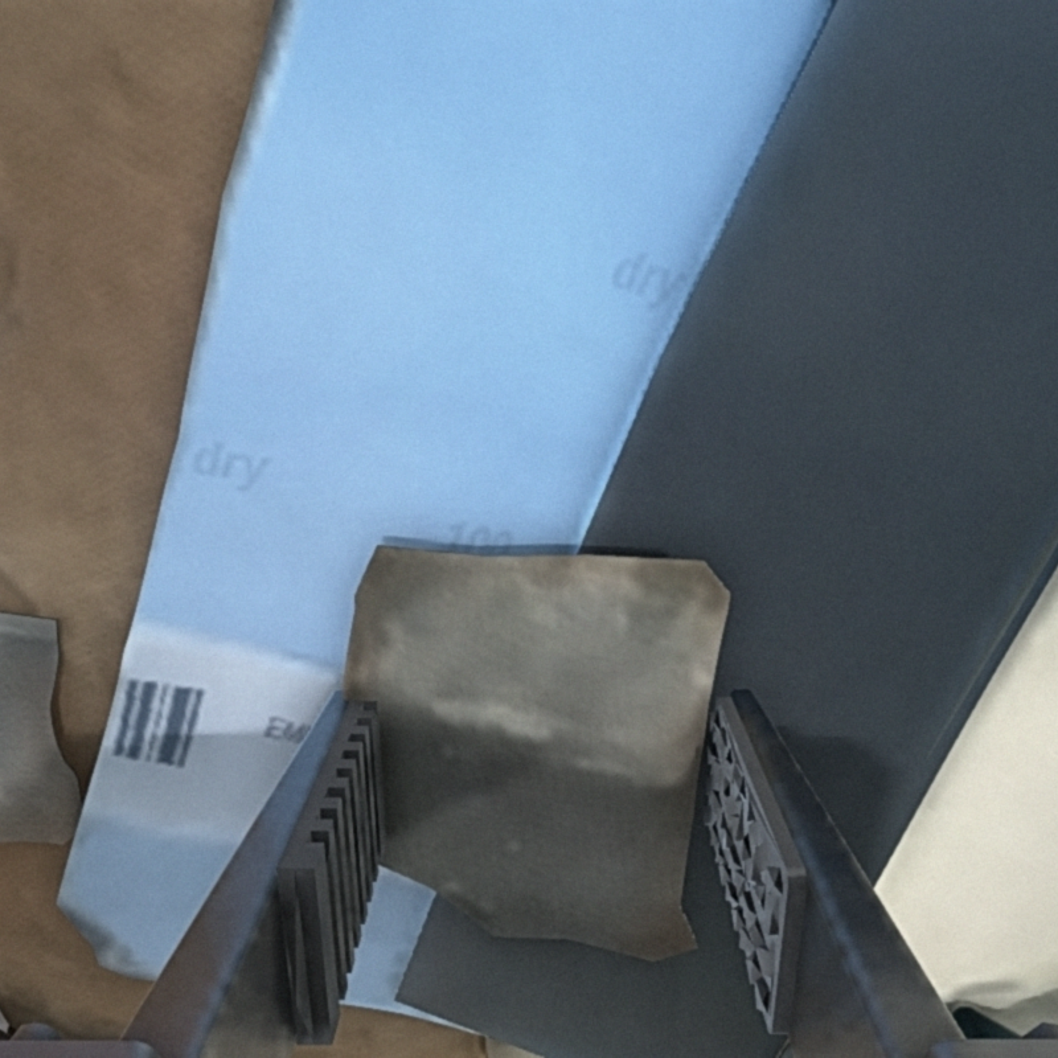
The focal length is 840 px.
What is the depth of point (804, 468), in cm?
13.3
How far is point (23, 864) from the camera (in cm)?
16.1
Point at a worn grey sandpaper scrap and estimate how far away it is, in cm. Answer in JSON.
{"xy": [571, 815], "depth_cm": 12.6}
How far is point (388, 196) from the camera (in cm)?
11.9
